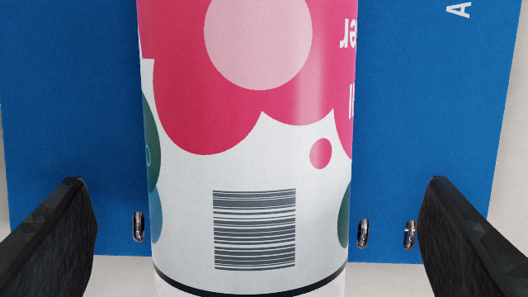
How much more must the gripper move forward for its fingers to be level with point 492,33 (mm)? Reply in plain English.

About 56 millimetres, forward only.

How far must you still advance to be level with point 514,135 (mm)? Reply in plain English.

I'd say 56 millimetres.

how much to nudge the hand left or right for point 492,33
Give it in mm. Reply in plain English.

Probably 86 millimetres to the right.

How much farther forward along the approach axis is point 506,50 than the fingertips (mm)? Reply in plain English.

I'd say 54 millimetres.

State whether point 506,50 appears left or right of the gripper. Reply in plain English.

Looks like right.

Checking alignment with point 514,135: does the arm go left or right? Reply in plain English.

Hmm, right.

